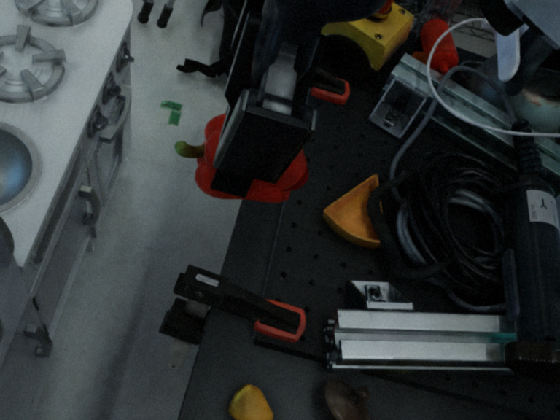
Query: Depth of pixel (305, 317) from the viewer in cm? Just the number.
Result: 47
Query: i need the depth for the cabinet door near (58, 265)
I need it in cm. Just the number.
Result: 94
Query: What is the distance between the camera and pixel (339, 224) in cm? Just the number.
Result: 51
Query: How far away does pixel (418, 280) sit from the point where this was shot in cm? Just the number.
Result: 48
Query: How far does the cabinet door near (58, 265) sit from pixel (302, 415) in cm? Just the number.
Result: 62
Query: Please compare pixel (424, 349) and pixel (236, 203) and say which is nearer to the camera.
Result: pixel (424, 349)
